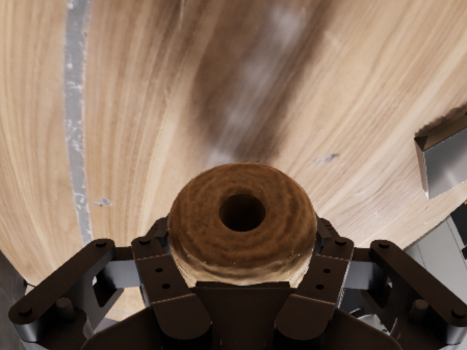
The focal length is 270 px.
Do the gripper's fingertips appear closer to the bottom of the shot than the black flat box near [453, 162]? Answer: Yes.
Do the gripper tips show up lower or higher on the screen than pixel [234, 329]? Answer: Higher.
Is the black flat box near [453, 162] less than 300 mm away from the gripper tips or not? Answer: Yes.
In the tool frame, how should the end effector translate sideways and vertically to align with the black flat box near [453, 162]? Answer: 201 mm to the right and 23 mm up.
